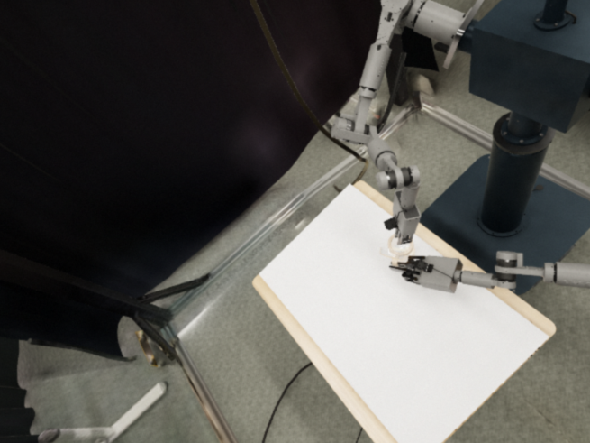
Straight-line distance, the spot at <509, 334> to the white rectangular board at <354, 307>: 0.5 meters.
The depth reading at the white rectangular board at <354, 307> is 1.3 meters.
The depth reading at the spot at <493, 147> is 1.2 meters.
